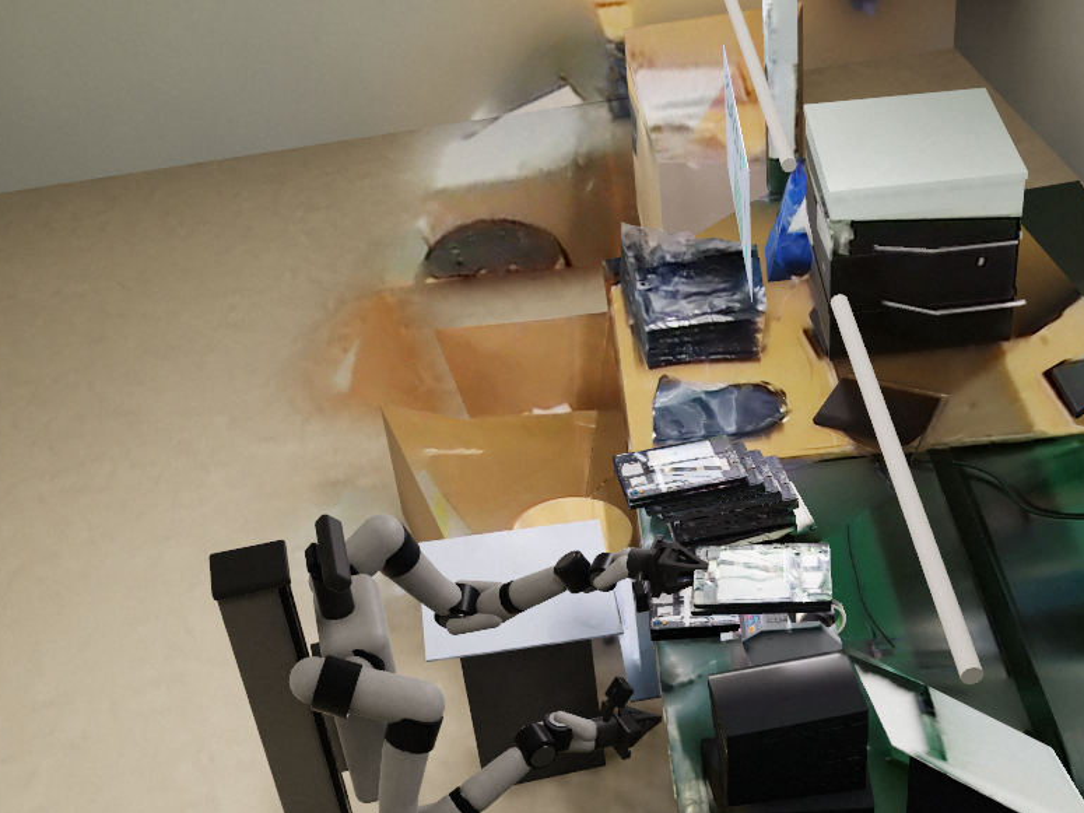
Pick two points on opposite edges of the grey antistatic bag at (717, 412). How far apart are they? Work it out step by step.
True size ≈ 31.7 cm
Endpoints: (653, 412), (788, 412)
Apparent size = 788 − 653 = 135 px
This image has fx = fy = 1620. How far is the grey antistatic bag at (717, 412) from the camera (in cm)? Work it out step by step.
Distance = focal length × true size / apparent size = 1620 × 31.7 / 135 = 380.4 cm
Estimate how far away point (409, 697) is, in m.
2.700
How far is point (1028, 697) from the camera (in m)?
3.052
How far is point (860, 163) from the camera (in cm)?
372.2
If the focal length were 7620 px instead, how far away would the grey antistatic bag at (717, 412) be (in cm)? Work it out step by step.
Distance = focal length × true size / apparent size = 7620 × 31.7 / 135 = 1789.3 cm
